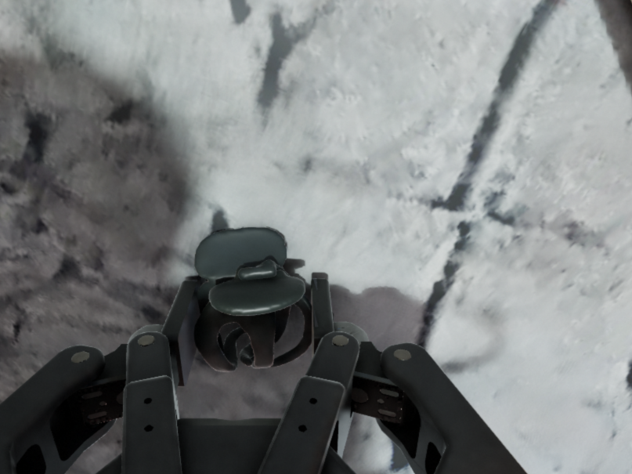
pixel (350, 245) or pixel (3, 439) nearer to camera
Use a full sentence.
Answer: Between pixel (3, 439) and pixel (350, 245), the nearer to the camera turns out to be pixel (3, 439).
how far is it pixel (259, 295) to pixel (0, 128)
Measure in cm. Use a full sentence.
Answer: Measured in 3D, the distance from pixel (259, 295) to pixel (0, 128) is 11.1 centimetres.
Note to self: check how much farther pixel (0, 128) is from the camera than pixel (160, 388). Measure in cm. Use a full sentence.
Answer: Along the optical axis, pixel (0, 128) is offset behind pixel (160, 388) by 4.5 centimetres.
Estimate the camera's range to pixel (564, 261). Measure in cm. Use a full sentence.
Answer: The scene depth at pixel (564, 261) is 19.8 centimetres.
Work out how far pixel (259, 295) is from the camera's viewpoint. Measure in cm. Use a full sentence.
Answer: Measured from the camera, pixel (259, 295) is 15.5 centimetres away.
